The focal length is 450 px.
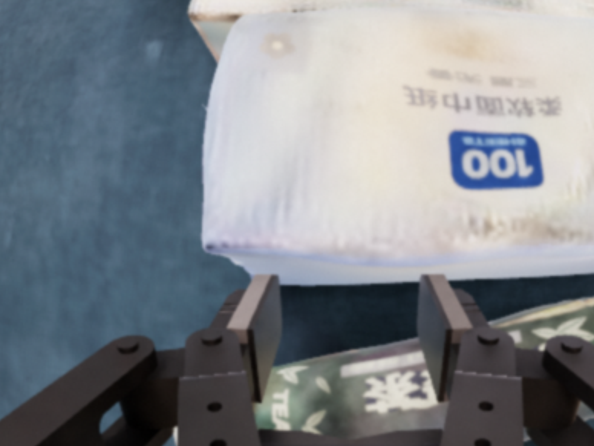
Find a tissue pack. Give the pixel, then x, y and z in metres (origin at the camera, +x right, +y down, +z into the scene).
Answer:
(492, 190), at (0.066, -0.011, 0.143)

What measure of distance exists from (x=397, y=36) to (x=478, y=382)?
0.132 metres

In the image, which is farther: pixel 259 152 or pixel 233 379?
pixel 259 152

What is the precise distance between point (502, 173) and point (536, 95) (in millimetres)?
38

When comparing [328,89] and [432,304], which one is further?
[328,89]

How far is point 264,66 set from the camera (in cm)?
15.5

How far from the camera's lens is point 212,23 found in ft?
0.678

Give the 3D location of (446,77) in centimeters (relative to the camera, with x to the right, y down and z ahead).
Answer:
(5.5, -5.4, 15.4)

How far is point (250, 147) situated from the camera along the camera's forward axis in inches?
5.80

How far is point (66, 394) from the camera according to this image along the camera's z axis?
0.075 meters

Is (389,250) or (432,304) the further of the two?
(389,250)

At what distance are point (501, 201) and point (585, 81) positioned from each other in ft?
0.217

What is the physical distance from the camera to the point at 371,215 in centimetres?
14.1

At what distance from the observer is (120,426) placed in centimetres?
9.4

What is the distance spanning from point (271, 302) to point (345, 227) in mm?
34

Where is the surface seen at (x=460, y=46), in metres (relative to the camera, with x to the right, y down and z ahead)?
(0.062, -0.068, 0.156)

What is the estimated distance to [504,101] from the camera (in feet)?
0.499

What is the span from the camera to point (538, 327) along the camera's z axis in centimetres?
16.4
